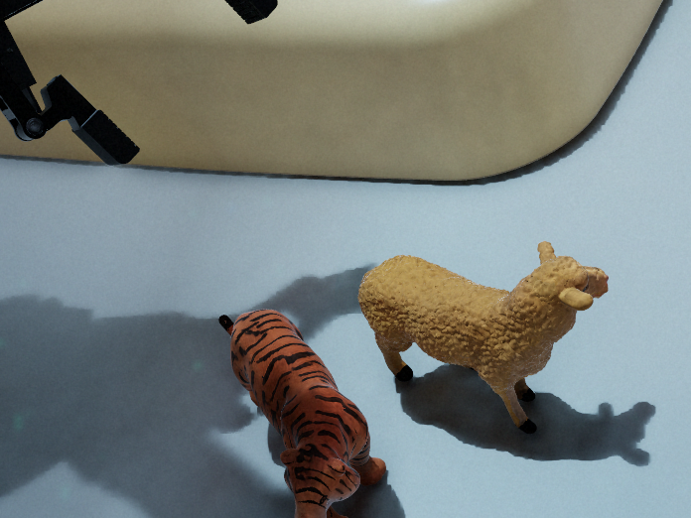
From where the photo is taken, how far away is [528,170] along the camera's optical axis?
55.7 cm

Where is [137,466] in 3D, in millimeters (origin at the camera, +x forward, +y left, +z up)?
(494, 73, -73)

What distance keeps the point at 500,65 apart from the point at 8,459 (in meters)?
0.236

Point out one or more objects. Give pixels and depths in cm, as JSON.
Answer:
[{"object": "yellow animal toy", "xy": [445, 320], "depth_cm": 43.0}, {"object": "orange tiger toy", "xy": [303, 428], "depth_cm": 40.8}]

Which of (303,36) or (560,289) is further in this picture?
(303,36)

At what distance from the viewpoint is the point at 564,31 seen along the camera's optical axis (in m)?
0.541

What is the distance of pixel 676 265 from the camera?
48.9 centimetres

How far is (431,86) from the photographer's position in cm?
53.8

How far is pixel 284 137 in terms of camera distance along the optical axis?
0.590 metres

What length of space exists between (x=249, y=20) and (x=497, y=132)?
0.122 m

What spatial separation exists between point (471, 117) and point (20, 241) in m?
0.219

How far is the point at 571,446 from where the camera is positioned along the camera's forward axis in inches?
17.36

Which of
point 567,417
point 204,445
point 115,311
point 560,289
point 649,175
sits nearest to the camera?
point 560,289

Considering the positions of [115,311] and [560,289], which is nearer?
[560,289]

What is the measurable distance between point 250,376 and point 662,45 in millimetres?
257

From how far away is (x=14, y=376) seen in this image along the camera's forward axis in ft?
1.823

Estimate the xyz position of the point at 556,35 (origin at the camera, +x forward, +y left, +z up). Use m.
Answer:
(0.538, -0.081, 0.086)

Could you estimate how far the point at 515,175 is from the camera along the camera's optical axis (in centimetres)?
55.7
